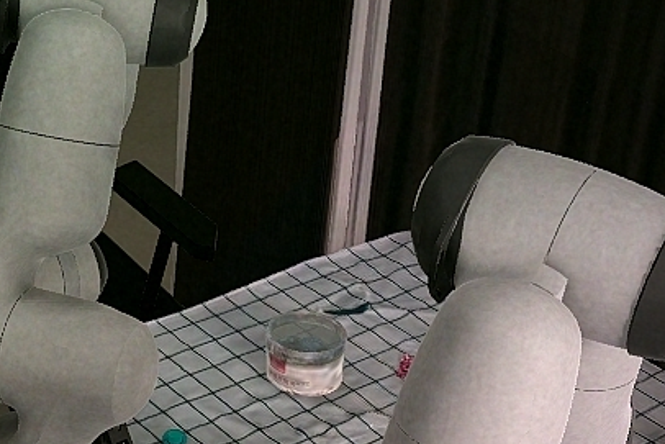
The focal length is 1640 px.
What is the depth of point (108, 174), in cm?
143.9
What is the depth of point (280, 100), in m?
2.806
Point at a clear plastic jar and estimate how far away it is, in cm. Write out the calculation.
Location: (290, 374)
Edge pixels: (267, 369), (342, 376)
Size in the image = √((342 - 267)² + (376 - 369)²) = 75 px
Actual size ≈ 9.4 cm
Distance from the camera = focal length × actual size / size in the image = 1640 × 9.4 / 75 = 205.5 cm
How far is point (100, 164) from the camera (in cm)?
142.4
